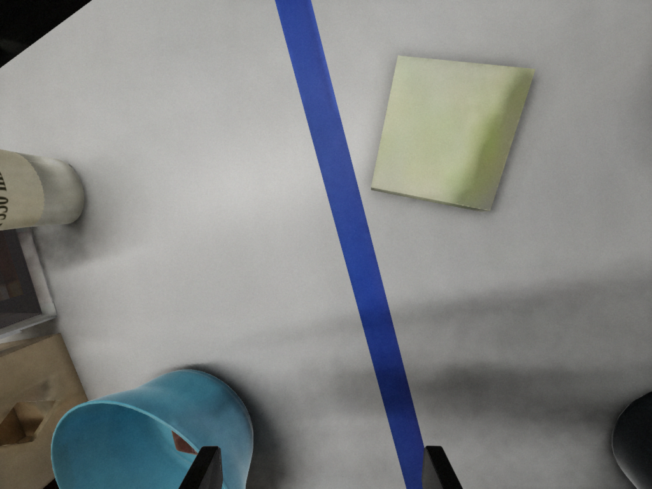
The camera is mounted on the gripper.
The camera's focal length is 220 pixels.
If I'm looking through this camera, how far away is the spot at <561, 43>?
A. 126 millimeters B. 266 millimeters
A
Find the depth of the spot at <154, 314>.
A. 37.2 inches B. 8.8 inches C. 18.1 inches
B
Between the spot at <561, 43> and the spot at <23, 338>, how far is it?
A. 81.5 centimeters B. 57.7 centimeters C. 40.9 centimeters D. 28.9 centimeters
B
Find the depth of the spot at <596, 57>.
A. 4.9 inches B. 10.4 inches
A
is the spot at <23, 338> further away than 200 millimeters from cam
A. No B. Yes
B
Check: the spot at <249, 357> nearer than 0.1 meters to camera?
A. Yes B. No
B
